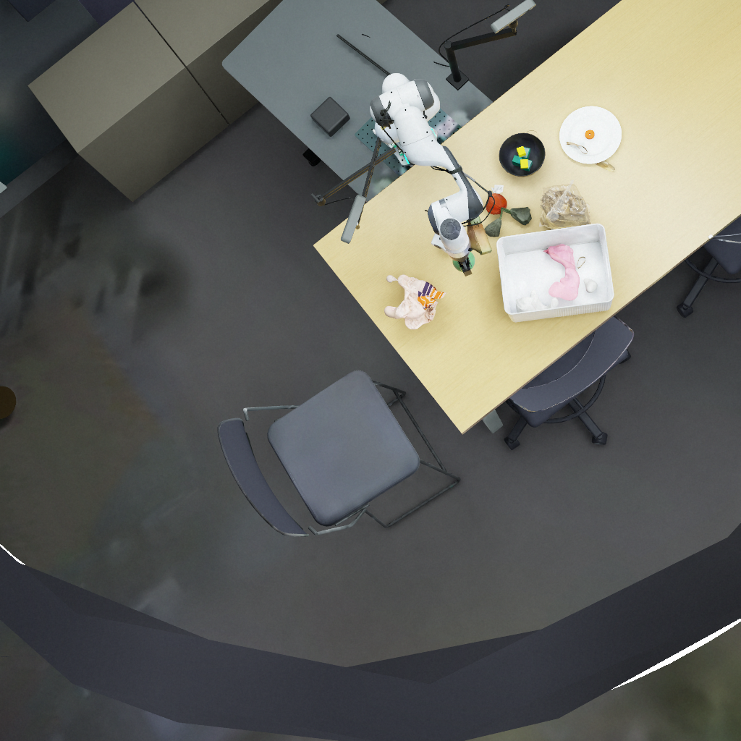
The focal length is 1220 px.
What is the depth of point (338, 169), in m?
4.809
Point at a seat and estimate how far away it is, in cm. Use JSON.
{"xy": [369, 457], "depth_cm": 466.1}
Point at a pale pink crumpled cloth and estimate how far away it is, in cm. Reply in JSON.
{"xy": [411, 310], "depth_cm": 440.2}
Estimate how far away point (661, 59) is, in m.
4.534
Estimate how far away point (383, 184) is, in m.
4.761
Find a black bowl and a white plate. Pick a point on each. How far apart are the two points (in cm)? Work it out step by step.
Black bowl: at (509, 148), depth ≈ 455.2 cm
White plate: at (608, 132), depth ≈ 451.4 cm
Difference in the image plane ≈ 36.7 cm
Depth difference = 455.2 - 451.4 = 3.8 cm
Distance = √(difference in the image plane² + depth difference²) = √(36.7² + 3.8²) = 36.9 cm
